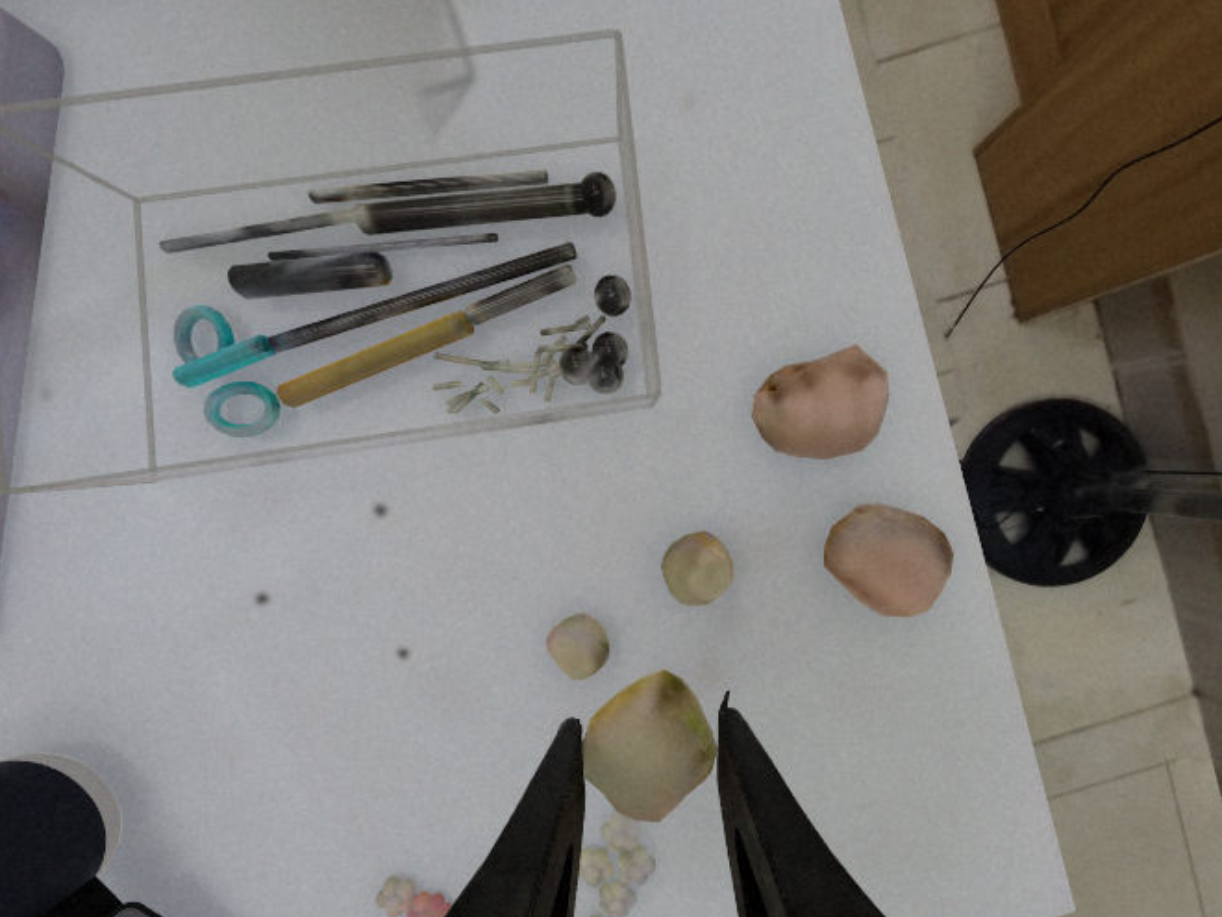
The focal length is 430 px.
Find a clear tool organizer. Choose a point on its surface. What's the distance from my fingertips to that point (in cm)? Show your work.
Where the fingertips would meet: pixel (651, 733), depth ≈ 9.2 cm
Clear tool organizer: pixel (87, 202), depth ≈ 12.8 cm
Forward = object depth - fingertip depth = 12.8 - 9.2 = 3.6 cm
Right of the fingertips ≈ -16.8 cm
Down from the fingertips ≈ -13.7 cm
Straight-line distance = sqrt(forward^2 + right^2 + down^2) = sqrt(3.6^2 + (-16.8)^2 + (-13.7)^2) = 22.0 cm
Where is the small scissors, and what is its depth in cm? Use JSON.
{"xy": [273, 345], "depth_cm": 13.4}
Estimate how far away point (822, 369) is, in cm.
12.8
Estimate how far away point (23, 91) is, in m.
0.130
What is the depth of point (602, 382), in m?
0.132
